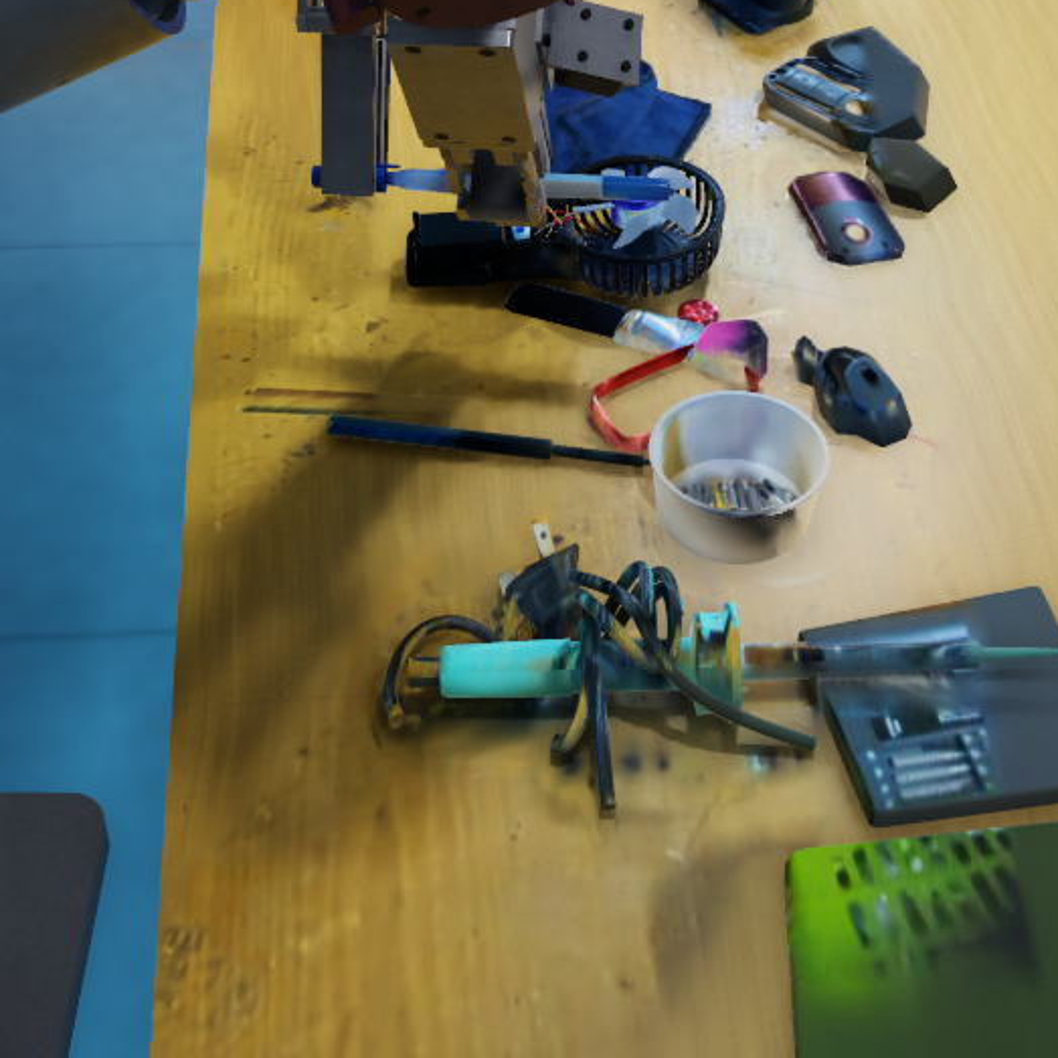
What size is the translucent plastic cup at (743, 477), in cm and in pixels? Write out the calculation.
True size ≈ 6.5 cm
Edge pixels: (653, 477), (827, 477)
Size in the image = 827 − 653 = 174 px
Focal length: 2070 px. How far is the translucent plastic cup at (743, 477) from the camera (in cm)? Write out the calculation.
Distance = focal length × true size / size in the image = 2070 × 6.5 / 174 = 77.3 cm
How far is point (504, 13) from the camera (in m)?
0.503
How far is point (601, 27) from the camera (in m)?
0.718
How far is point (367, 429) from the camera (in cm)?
81.7
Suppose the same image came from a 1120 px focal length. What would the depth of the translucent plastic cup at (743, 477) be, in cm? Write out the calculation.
Distance = focal length × true size / size in the image = 1120 × 6.5 / 174 = 41.8 cm
